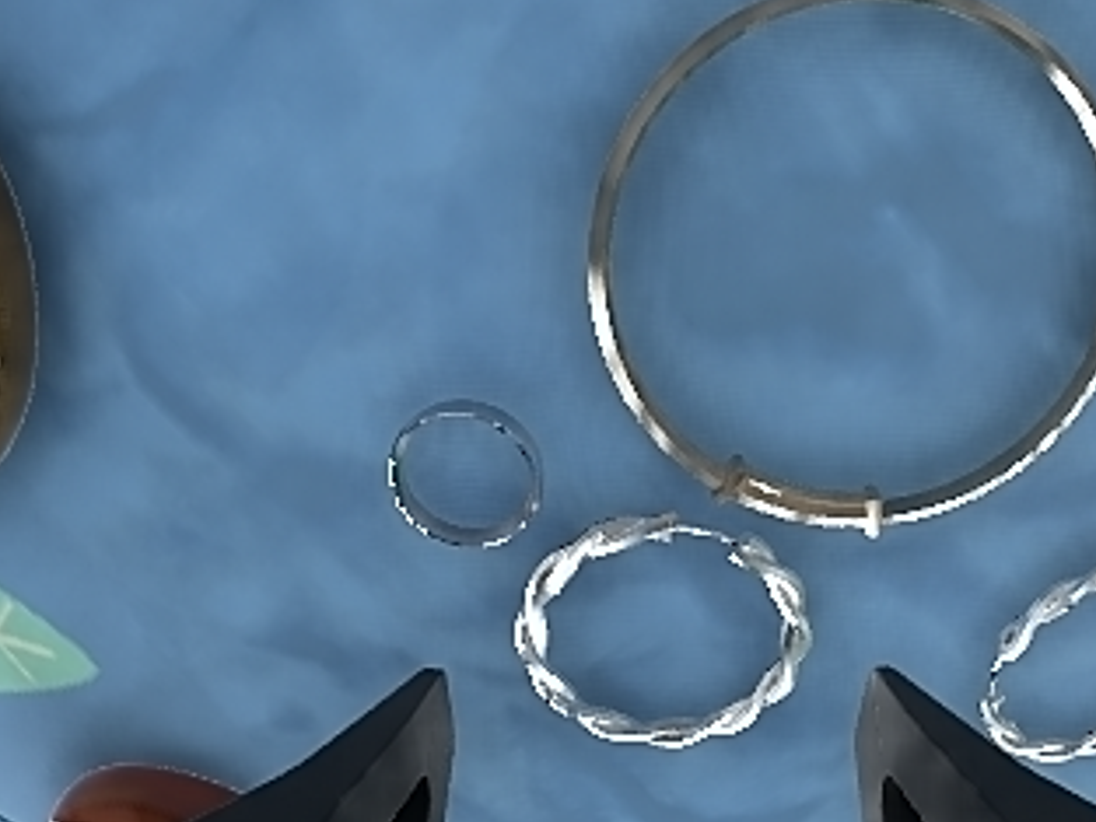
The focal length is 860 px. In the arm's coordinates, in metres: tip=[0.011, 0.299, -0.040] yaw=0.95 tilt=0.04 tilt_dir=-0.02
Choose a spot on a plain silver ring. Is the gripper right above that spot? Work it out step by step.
Plain silver ring: pixel (425, 526)
Going straight down, the gripper lands at: (653, 639)
Gap right in the picture ≈ -0.031 m
Gap up in the picture ≈ 0.020 m
Picture right, in the arm's axes = (cos(yaw), sin(yaw)) = (cos(0.95), sin(0.95)) = (0.582, 0.813)
Picture up, in the arm's axes = (-sin(yaw), cos(yaw)) = (-0.813, 0.582)
Move = gap right · picture right + gap up · picture up = -0.031 · (0.582, 0.813) + 0.020 · (-0.813, 0.582) = (-0.034, -0.014) m
Goal = tip + move = (0.011, 0.299) + (-0.034, -0.014) = (-0.023, 0.285) m
Distance to move = √((-0.034)² + (-0.014)²) = 0.037 m
Lined up (within 0.02 m)? 0.037 ≥ 0.02, so no
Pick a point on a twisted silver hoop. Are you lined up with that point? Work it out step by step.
Twisted silver hoop: pixel (533, 655)
Going straight down, the gripper lands at: (653, 639)
Gap right in the picture ≈ -0.017 m
Gap up in the picture ≈ -0.001 m
Picture right, in the arm's axes = (cos(yaw), sin(yaw)) = (cos(0.95), sin(0.95)) = (0.582, 0.813)
Picture up, in the arm's axes = (-sin(yaw), cos(yaw)) = (-0.813, 0.582)
Move = gap right · picture right + gap up · picture up = -0.017 · (0.582, 0.813) + (-0.001) · (-0.813, 0.582) = (-0.009, -0.014) m
Goal = tip + move = (0.011, 0.299) + (-0.009, -0.014) = (0.002, 0.285) m
Distance to move = √((-0.009)² + (-0.014)²) = 0.017 m
Lined up (within 0.02 m)? 0.017 < 0.02, so yes
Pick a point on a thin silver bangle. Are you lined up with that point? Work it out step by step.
Thin silver bangle: pixel (971, 8)
Going straight down, the gripper lands at: (653, 639)
Gap right in the picture ≈ 0.033 m
Gap up in the picture ≈ 0.088 m
Picture right, in the arm's axes = (cos(yaw), sin(yaw)) = (cos(0.95), sin(0.95)) = (0.582, 0.813)
Picture up, in the arm's axes = (-sin(yaw), cos(yaw)) = (-0.813, 0.582)
Move = gap right · picture right + gap up · picture up = 0.033 · (0.582, 0.813) + 0.088 · (-0.813, 0.582) = (-0.052, 0.078) m
Goal = tip + move = (0.011, 0.299) + (-0.052, 0.078) = (-0.041, 0.377) m
Distance to move = √((-0.052)² + 0.078²) = 0.094 m
Lined up (within 0.02 m)? 0.094 ≥ 0.02, so no
